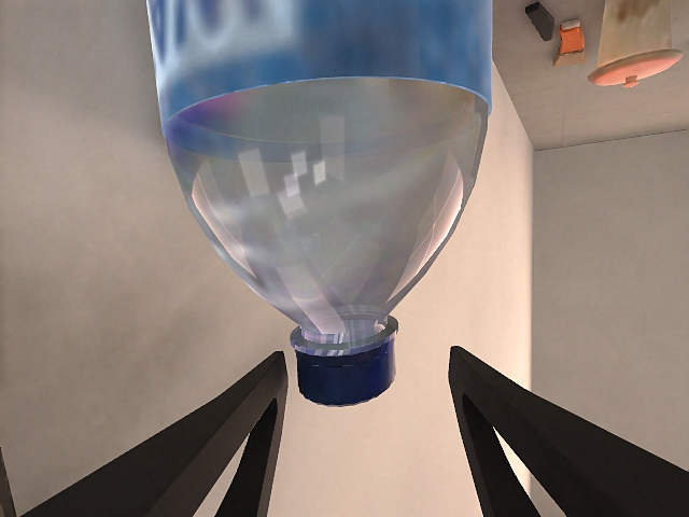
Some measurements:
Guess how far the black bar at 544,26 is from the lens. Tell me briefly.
471 mm.

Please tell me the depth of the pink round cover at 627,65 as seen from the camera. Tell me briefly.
Estimated at 385 mm.

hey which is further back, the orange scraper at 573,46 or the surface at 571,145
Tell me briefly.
The surface at 571,145 lies farther out.

